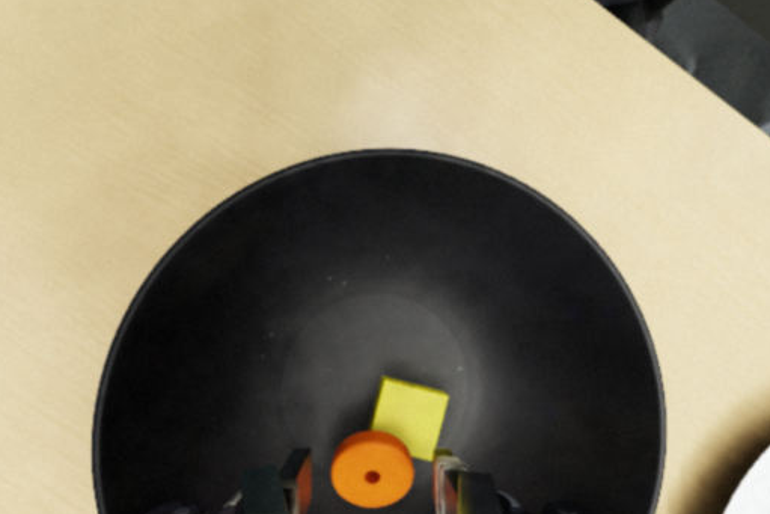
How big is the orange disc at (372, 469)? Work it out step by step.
Real size ~ 3.5 cm
Edges: (331, 469), (414, 469)
Apparent size = 414 - 331 = 83 px
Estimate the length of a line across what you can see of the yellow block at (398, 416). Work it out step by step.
Real size ~ 3.3 cm
Edges: (372, 409), (441, 427)
Apparent size = sqrt((441 - 372)**2 + (427 - 409)**2) = 71 px
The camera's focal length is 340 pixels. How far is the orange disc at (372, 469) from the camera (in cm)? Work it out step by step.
Distance = focal length * real size / apparent size = 340 * 3.5 / 83 = 14.3 cm
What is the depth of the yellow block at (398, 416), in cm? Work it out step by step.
Distance = focal length * real size / apparent size = 340 * 3.3 / 71 = 15.8 cm
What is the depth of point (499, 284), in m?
0.15
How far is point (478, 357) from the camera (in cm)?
16.5
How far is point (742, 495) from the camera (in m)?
0.16
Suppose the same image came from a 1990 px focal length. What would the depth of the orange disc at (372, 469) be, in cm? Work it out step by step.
Distance = focal length * real size / apparent size = 1990 * 3.5 / 83 = 83.9 cm
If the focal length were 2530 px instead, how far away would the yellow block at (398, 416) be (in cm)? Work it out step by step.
Distance = focal length * real size / apparent size = 2530 * 3.3 / 71 = 117.6 cm
